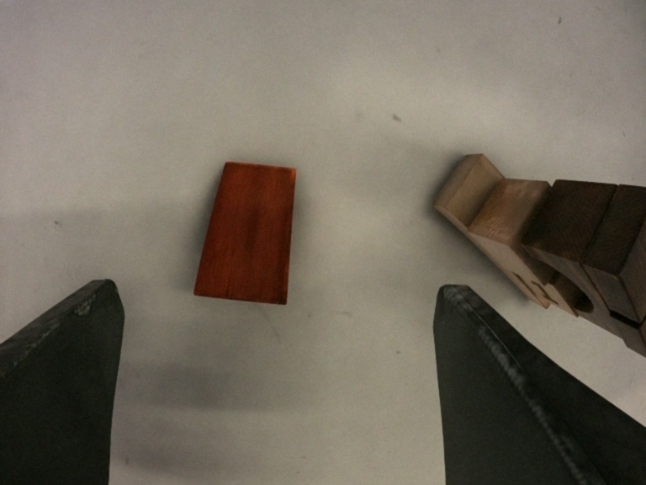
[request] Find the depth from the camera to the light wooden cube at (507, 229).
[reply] I'd say 0.108m.
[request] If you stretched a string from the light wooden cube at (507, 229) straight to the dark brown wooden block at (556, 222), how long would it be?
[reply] They're about 0.020m apart.
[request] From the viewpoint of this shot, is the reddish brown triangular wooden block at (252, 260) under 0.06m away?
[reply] no
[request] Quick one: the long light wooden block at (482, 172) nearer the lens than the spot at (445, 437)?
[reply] no
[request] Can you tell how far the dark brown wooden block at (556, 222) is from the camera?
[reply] Its depth is about 0.090m.
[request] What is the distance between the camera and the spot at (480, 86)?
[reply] Roughly 0.136m from the viewpoint.
